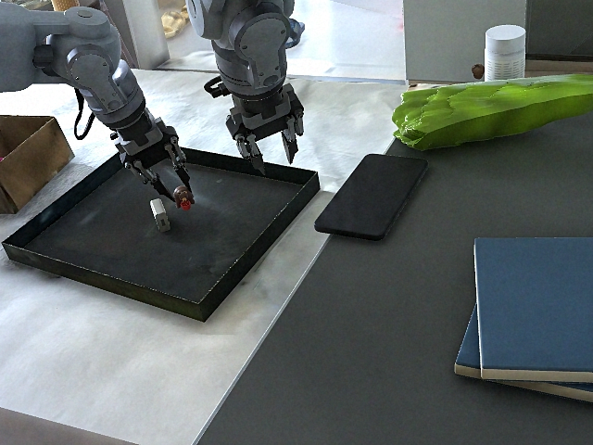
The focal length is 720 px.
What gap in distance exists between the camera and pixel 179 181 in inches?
50.22

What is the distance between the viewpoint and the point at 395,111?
83.9cm

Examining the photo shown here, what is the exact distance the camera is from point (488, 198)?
718 mm

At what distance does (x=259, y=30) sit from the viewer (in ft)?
2.15

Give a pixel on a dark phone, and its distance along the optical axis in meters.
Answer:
[382,204], 0.720 meters

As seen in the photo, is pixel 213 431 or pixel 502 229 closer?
pixel 213 431

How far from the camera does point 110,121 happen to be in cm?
99.4

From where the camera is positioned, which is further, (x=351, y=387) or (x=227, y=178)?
(x=227, y=178)

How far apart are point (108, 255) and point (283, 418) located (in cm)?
68.3

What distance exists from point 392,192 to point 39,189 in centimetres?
78.5

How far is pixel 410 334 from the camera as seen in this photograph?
1.869ft

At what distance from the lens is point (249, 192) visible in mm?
1212

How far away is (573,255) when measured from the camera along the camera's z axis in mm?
580

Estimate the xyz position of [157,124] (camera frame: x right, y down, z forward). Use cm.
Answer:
(-20.3, -14.2, 104.8)

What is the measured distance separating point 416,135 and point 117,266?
531mm

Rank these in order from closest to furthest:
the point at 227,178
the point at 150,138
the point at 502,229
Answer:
the point at 502,229 → the point at 150,138 → the point at 227,178

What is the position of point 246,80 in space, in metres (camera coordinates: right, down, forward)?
(-0.052, -0.147, 0.745)

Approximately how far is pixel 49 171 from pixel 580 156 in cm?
92.9
